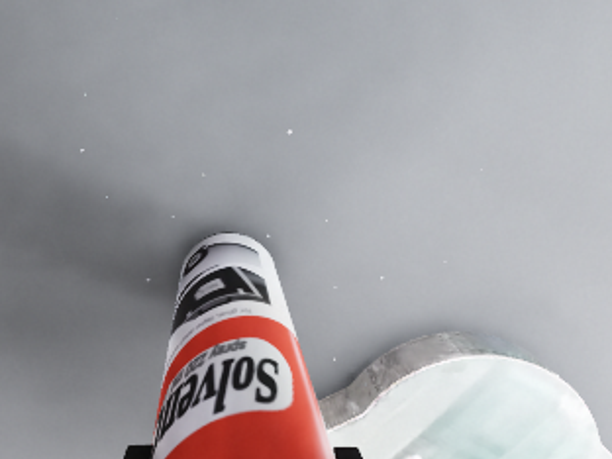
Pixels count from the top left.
Input: Has pixel (344, 218) got more than 390 millimetres of space between it and the camera? Write 1 for yes and 0 for no.
Output: 0
Input: Guess how far pixel (265, 238) is from the lens. Answer in a sentence.
Output: I'd estimate 224 millimetres.
Input: Estimate the real-world distance between pixel (71, 106) and pixel (344, 218). Answer in a sentence.
Output: I get 160 millimetres.
Input: Please compare pixel (254, 257) and pixel (248, 393) and say which is nearer to the camera. Answer in a sentence.
Output: Pixel (248, 393) is in front.
Input: Depth of pixel (477, 95) from the viewer? Answer in a sentence.
Output: It's roughly 224 millimetres from the lens.
Input: Would you say pixel (440, 267) or pixel (71, 106) is farther from the camera? Answer in a sentence.
Output: I think pixel (440, 267).
Input: Judging from the image, how far is pixel (265, 238) from pixel (477, 95)? Tell me briefly.
Output: approx 137 millimetres
